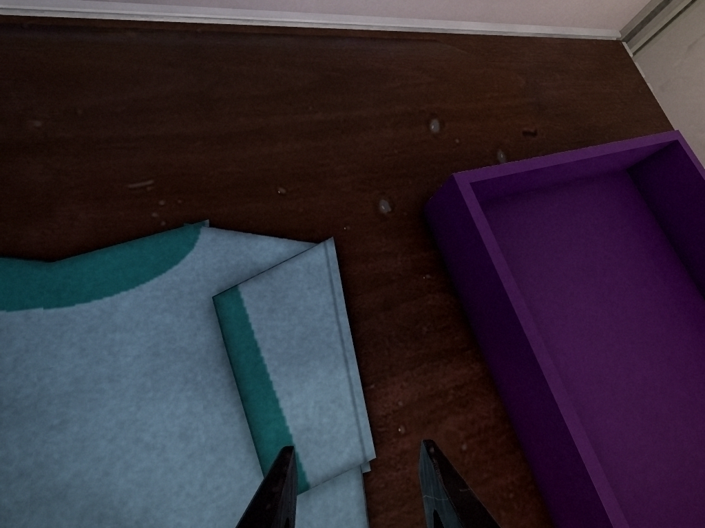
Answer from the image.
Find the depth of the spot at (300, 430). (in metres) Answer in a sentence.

The spot at (300, 430) sits 0.158 metres from the camera.

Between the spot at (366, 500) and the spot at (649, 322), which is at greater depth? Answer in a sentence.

Comparing how far the spot at (366, 500) and the spot at (649, 322) are from the camera, the farther is the spot at (649, 322).

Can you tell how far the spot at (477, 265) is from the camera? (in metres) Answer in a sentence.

The camera's distance to the spot at (477, 265) comes out to 0.185 metres.

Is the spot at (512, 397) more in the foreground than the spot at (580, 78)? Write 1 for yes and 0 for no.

1

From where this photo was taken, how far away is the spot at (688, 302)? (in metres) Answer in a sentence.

The camera depth at the spot at (688, 302) is 0.246 metres.

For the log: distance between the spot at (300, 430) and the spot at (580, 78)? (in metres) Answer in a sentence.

distance from the spot at (300, 430) to the spot at (580, 78) is roughly 0.392 metres

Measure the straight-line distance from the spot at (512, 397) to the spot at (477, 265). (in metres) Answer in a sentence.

The 3D distance between the spot at (512, 397) and the spot at (477, 265) comes to 0.078 metres.

